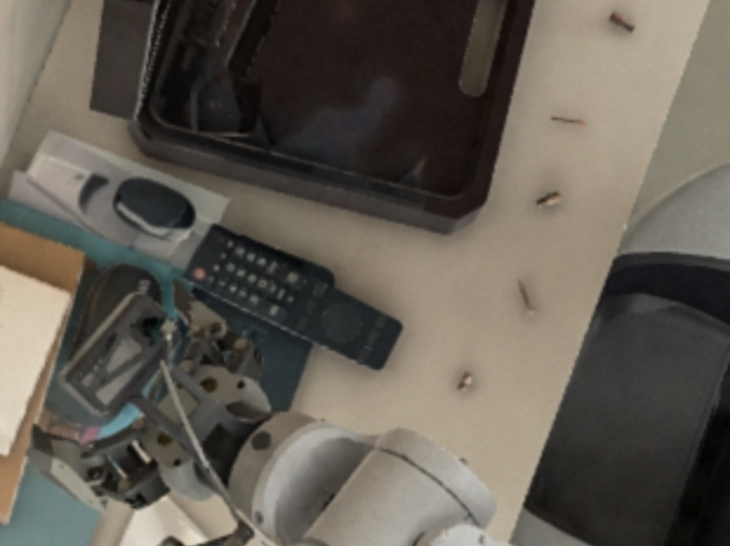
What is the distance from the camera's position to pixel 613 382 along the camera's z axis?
2692mm

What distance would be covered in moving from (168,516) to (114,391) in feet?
1.595

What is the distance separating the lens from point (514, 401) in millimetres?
2136

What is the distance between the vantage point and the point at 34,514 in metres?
2.062

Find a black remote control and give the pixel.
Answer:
(361, 325)

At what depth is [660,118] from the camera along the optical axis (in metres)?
2.206

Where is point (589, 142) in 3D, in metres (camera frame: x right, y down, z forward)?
(0.168, -0.098, 2.194)

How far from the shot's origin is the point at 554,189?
7.157 ft

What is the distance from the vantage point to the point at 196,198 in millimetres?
2144

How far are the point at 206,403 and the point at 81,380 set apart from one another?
0.073 m

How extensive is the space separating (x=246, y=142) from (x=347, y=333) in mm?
158

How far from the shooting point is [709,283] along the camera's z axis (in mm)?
2642

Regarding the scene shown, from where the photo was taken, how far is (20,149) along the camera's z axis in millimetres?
2139

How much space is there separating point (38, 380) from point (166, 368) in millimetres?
469

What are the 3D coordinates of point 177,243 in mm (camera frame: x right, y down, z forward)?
(-138, -22, 2134)
